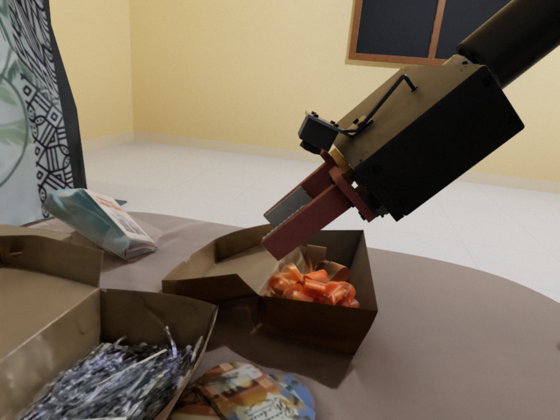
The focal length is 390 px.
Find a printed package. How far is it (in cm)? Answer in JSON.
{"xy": [109, 225], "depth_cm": 49.9}
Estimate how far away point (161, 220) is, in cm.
66.0
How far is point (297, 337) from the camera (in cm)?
37.6
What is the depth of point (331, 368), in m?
0.349
